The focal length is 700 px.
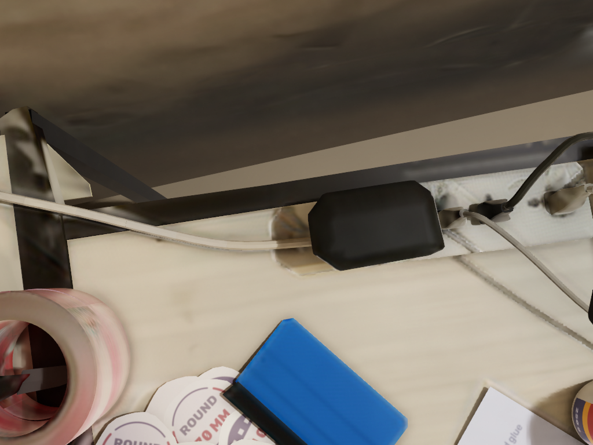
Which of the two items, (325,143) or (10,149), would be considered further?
(325,143)

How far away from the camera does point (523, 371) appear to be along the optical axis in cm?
56.9

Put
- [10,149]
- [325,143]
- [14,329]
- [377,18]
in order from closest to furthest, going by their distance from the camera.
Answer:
[14,329], [10,149], [377,18], [325,143]

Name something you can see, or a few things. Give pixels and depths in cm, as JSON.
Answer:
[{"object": "blue squeegee", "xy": [289, 406], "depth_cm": 55.7}, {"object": "white flat cord", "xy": [117, 222], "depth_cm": 56.6}, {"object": "pink tape roll", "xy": [89, 391], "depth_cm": 46.2}, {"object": "black adapter plug", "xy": [381, 236], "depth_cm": 51.4}, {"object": "black power plug", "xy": [509, 205], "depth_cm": 50.1}, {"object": "long thin cord", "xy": [534, 260], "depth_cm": 50.7}]

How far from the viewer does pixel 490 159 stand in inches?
22.98

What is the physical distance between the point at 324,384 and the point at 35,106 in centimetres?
40.1

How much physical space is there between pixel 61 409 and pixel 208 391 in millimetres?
132

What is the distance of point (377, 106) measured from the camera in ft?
3.430

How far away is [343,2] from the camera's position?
0.608m

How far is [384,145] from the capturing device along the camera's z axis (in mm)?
1308

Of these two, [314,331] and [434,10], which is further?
[434,10]

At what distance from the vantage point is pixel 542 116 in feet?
4.313

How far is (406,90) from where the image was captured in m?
0.985

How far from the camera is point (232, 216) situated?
0.578 m

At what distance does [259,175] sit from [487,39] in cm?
57.8

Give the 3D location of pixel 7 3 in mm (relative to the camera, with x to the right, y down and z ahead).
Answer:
(-198, -150, 476)

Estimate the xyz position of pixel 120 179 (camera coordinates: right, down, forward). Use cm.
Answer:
(-22.3, -5.4, 88.1)

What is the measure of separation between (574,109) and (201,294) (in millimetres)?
996
